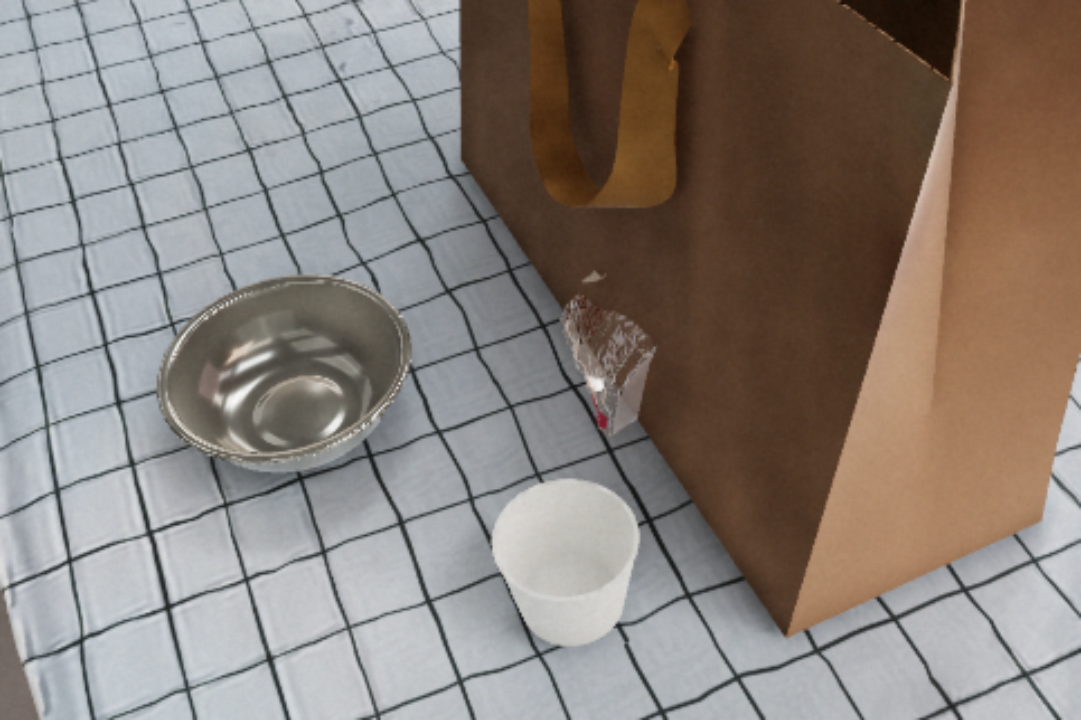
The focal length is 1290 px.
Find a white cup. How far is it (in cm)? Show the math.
Position in the image: (578, 555)
Endpoints: (539, 485), (608, 630)
Span in the image = √((608 − 539)² + (630 − 485)²) = 161 px
Real span ≈ 7.2 cm
Distance from the camera = focal length × real span / span in the image = 1290 × 7.2 / 161 = 57.7 cm
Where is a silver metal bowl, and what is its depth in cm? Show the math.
Position in the image: (242, 385)
Endpoints: (158, 373), (409, 373)
Span in the image = 409 − 158 = 251 px
Real span ≈ 12.9 cm
Distance from the camera = focal length × real span / span in the image = 1290 × 12.9 / 251 = 66.3 cm
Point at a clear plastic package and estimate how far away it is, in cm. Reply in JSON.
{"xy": [614, 343], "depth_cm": 64.7}
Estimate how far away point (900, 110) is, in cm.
39.3
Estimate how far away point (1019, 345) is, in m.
0.509
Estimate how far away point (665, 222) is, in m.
0.562
